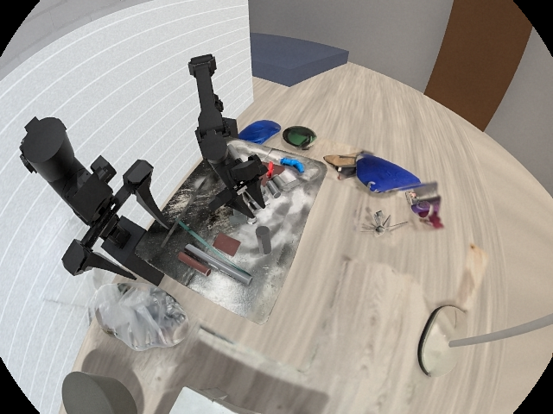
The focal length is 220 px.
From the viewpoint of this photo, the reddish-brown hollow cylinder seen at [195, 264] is 52 centimetres away.
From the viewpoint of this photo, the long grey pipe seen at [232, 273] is 51 centimetres away.
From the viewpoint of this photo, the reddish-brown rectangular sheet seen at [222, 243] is 58 centimetres away.
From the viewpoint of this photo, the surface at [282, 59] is 167 centimetres away.
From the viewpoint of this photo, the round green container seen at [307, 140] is 113 centimetres away.
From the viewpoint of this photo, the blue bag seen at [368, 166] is 99 centimetres away.
